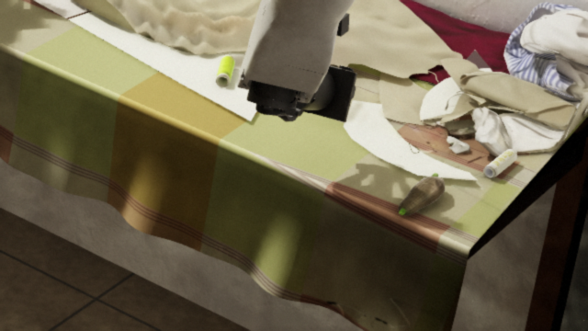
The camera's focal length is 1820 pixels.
**Question:** Any idea how far the crumpled beige fabric scrap at column 515, row 88 is from the brown elongated pod at column 412, row 200?
**Answer:** Around 0.35 m.

**Question:** hey which is further back, the brown elongated pod at column 412, row 200 or the spot at column 243, row 317
**Answer:** The spot at column 243, row 317.

**Question:** distance camera the spot at column 545, row 163
**Answer:** Around 2.53 m.

**Question:** distance camera the spot at column 127, row 307
**Answer:** Around 3.39 m.

**Question:** Say the depth of the crumpled beige fabric scrap at column 515, row 88.
**Answer:** Around 2.63 m.

**Question:** Tell me the distance from the camera to the spot at column 289, row 33.
**Answer:** Around 2.10 m.

**Question:** What's the depth of the spot at column 233, row 127 in this frame?
**Answer:** Around 2.52 m.

